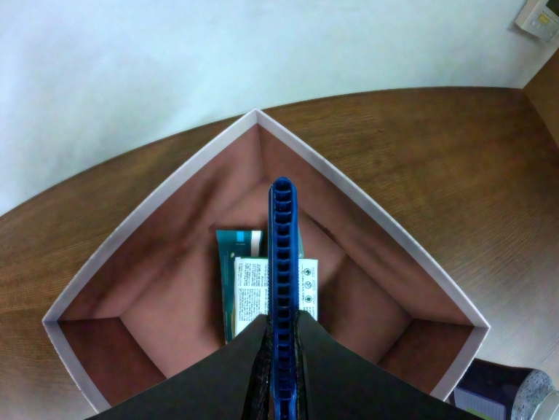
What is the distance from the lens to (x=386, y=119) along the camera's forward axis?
0.25m

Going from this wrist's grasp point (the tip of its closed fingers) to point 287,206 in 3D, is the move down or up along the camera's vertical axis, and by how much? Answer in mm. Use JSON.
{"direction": "up", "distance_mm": 44}

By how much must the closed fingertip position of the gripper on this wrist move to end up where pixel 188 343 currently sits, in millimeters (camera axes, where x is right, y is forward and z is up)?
(-76, 93, -66)

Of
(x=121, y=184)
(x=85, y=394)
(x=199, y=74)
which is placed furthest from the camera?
(x=121, y=184)

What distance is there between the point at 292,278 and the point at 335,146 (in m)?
0.18

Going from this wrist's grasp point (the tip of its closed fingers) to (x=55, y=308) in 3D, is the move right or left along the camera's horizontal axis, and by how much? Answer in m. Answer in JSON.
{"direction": "left", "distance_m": 0.136}

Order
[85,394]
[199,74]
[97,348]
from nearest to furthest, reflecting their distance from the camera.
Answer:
[85,394]
[97,348]
[199,74]

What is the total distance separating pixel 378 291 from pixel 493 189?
0.20m

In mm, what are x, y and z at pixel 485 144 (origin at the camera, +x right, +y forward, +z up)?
(273, 243, 87)

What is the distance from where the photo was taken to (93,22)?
97 millimetres

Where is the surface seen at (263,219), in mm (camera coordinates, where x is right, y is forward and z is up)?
(-14, 208, -8)

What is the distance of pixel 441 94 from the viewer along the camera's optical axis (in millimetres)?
267

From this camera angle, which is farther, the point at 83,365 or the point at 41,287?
the point at 41,287

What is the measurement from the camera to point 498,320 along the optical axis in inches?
6.90

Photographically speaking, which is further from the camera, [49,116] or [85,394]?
[49,116]

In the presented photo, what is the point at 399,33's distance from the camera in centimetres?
18.0

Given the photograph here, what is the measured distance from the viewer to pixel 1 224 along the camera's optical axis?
20.4 centimetres

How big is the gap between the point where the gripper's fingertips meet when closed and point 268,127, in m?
0.11

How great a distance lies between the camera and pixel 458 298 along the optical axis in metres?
0.11

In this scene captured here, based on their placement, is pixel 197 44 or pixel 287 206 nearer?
pixel 287 206

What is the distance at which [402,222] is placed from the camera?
210mm

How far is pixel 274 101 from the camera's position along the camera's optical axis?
0.795 ft

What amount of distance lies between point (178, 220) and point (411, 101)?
288mm

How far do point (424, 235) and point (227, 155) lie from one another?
187 millimetres

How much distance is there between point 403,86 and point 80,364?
41.0 centimetres

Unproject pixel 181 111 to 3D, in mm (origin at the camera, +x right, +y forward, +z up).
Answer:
(-94, 214, 94)

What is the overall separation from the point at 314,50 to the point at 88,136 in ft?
0.76
